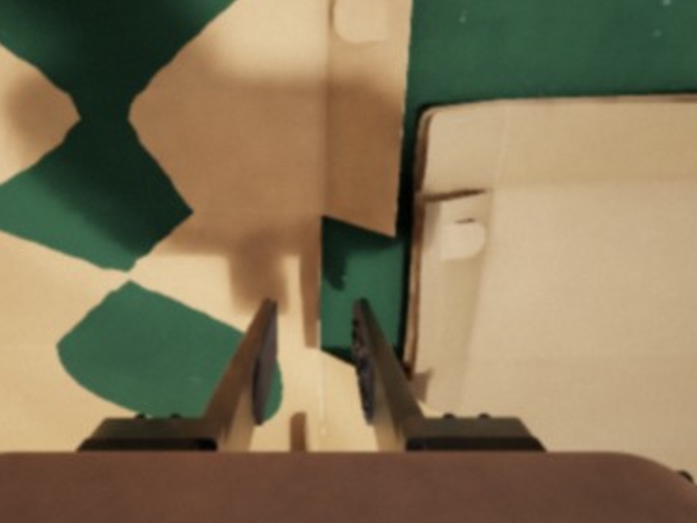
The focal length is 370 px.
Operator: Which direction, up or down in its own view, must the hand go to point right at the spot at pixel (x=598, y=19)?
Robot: It's up.
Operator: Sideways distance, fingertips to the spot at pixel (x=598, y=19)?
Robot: 11.9 centimetres right to line up with the spot at pixel (x=598, y=19).
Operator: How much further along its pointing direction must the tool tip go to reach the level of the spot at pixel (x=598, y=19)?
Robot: Around 1.0 centimetres forward.
